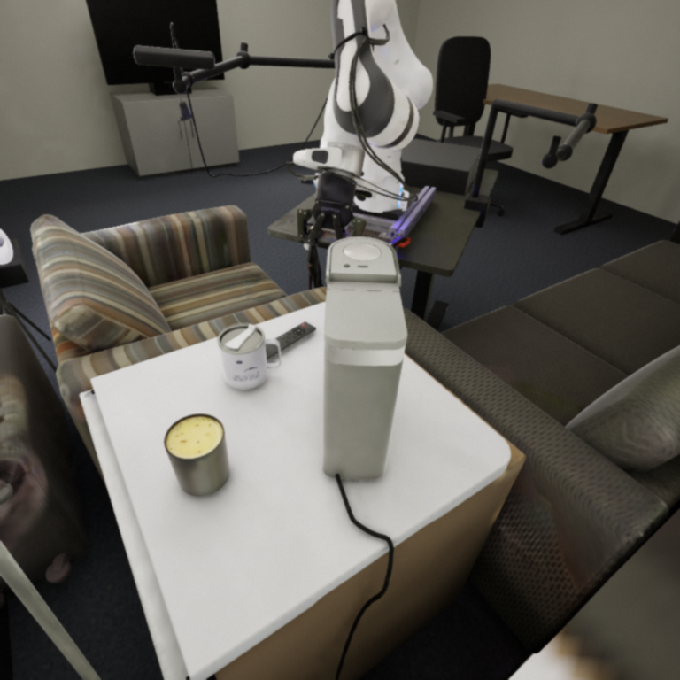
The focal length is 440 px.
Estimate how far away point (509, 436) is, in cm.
90.5
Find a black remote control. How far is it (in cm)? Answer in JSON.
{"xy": [305, 330], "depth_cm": 102.5}
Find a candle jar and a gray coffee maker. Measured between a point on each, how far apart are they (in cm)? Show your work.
Candle jar: pixel (191, 437), depth ~ 67.1 cm
Gray coffee maker: pixel (363, 305), depth ~ 61.6 cm
Offset across the image ~ 32.6 cm
Depth offset = 67.1 - 61.6 = 5.5 cm
Total distance = sqrt(offset across the image**2 + depth offset**2) = sqrt(32.6**2 + 5.5**2) = 33.1 cm
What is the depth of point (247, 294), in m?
1.609
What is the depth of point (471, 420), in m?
0.847
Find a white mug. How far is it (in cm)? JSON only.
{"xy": [243, 370], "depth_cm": 85.1}
